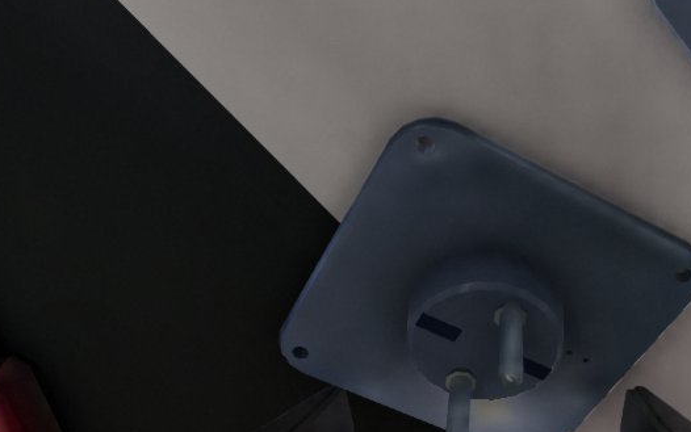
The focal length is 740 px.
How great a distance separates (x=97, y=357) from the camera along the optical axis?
170 mm

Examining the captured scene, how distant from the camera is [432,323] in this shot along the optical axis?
0.439 feet

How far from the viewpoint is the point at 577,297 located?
136 mm

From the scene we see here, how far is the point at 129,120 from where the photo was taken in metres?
0.137

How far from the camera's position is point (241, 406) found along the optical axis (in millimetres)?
172

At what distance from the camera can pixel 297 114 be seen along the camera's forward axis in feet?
0.424

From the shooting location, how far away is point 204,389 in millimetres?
171

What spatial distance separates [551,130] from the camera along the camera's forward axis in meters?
0.122

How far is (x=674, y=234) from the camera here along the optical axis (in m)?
0.127
